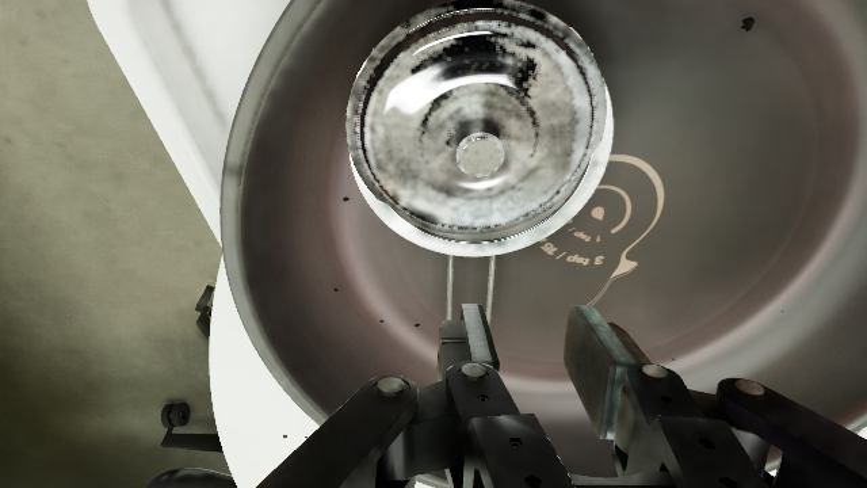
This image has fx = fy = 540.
[request] Approach-axis distance from fingertips to the round metal cookware near (511, 149), please. Use cm. Number only.
[reply] 4.8
[request] what in-plane offset gets the end effector aligned with the spot at pixel (568, 233) in the wrist cam view
Use cm. Number only. Count right and up as positive.
[reply] [4.0, 0.3]
[request] How far from the tips of my gripper is the small round metal container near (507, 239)? Use cm. Number only.
[reply] 7.0
